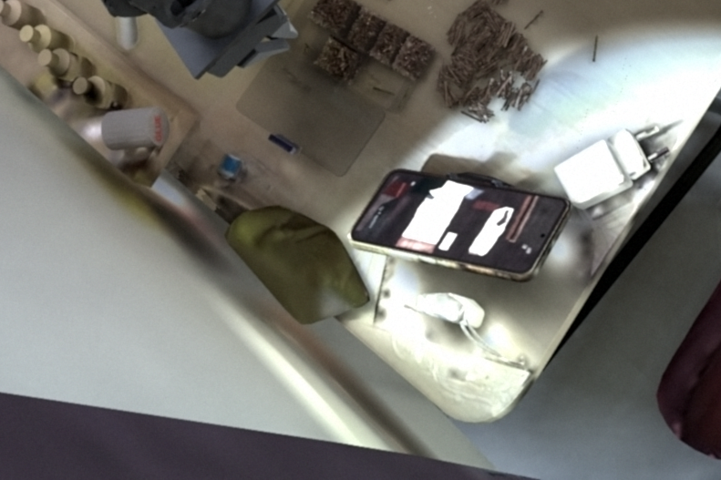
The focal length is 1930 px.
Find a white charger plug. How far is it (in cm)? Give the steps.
Location: (588, 168)
Edge pixels: (565, 190), (641, 149)
Apparent size = sqrt((641 - 565)^2 + (190 - 149)^2) = 86 px
Actual size: about 6.2 cm
Depth = focal length * actual size / apparent size = 1930 * 6.2 / 86 = 139.1 cm
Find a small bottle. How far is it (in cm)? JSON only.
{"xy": [104, 89], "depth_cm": 157.9}
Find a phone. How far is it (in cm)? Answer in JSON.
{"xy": [499, 219], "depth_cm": 138.7}
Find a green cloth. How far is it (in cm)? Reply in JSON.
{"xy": [304, 255], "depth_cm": 147.7}
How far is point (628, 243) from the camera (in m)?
1.612
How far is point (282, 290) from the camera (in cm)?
149.1
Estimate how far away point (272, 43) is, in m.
1.505
